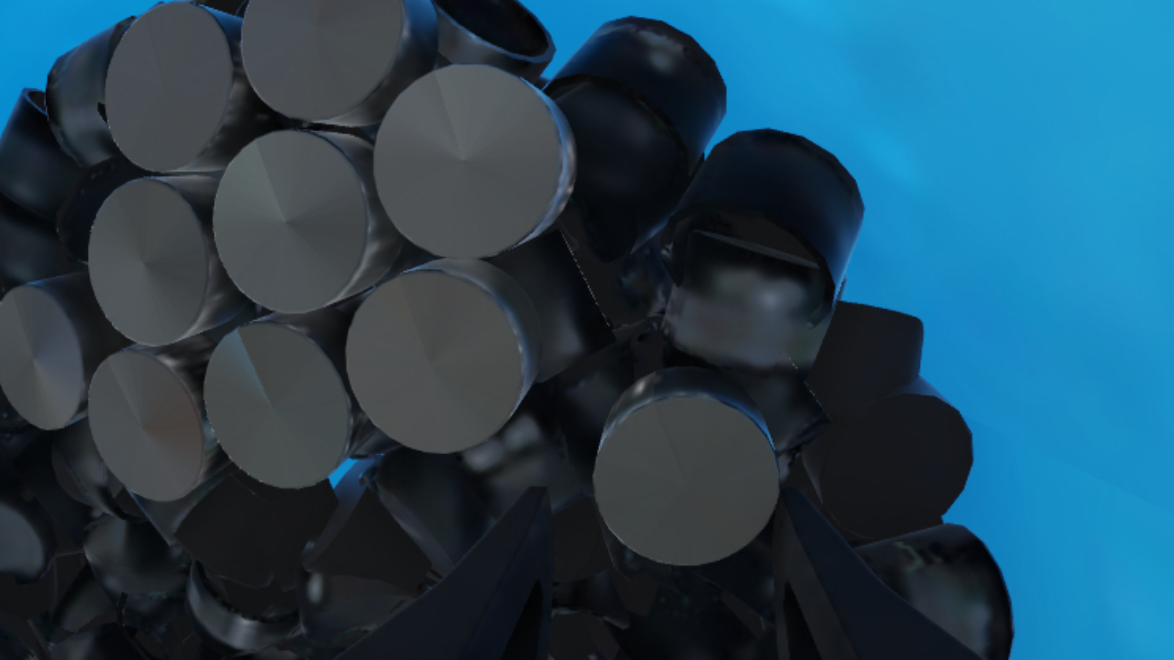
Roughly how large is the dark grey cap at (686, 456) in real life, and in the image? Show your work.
Physical size ~ 3.1 cm
Endpoints: (686, 367), (686, 565)
Size in pixels = 565 - 367 = 198 px
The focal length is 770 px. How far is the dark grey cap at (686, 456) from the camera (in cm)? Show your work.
Distance = focal length * physical size / size in pixels = 770 * 3.1 / 198 = 12.1 cm
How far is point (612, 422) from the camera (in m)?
0.115
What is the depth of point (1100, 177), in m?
0.069
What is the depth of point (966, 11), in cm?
6.9
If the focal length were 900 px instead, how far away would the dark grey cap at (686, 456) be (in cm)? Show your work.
Distance = focal length * physical size / size in pixels = 900 * 3.1 / 198 = 14.1 cm
